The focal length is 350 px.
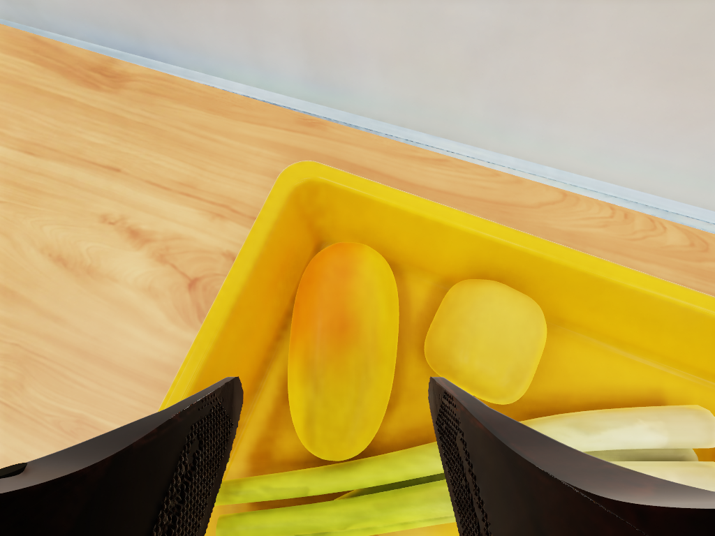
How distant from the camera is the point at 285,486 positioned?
0.178 m

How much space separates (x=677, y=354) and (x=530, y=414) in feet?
0.305

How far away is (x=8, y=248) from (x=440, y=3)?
0.330 metres

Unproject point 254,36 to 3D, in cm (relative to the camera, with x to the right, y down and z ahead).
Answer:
(-7.8, -17.4, 26.6)

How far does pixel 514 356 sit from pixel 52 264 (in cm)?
30.4

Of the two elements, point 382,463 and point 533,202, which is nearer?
point 382,463

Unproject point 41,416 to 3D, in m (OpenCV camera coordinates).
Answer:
(-0.196, 0.092, 0.220)

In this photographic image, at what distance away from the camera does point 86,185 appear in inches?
10.47

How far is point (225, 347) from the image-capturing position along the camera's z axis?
7.01 inches

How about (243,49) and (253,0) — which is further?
(243,49)

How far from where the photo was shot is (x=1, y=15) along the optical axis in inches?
13.52

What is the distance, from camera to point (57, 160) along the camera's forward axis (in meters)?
0.272

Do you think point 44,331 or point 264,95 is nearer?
point 44,331

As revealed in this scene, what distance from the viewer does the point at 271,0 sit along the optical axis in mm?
234

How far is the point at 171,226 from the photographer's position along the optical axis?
10.06 inches

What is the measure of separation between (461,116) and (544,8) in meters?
0.090

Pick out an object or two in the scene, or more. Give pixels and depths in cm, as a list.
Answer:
- yellow fake fruit [471, 336]: 17.8 cm

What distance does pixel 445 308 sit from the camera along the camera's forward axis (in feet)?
0.652
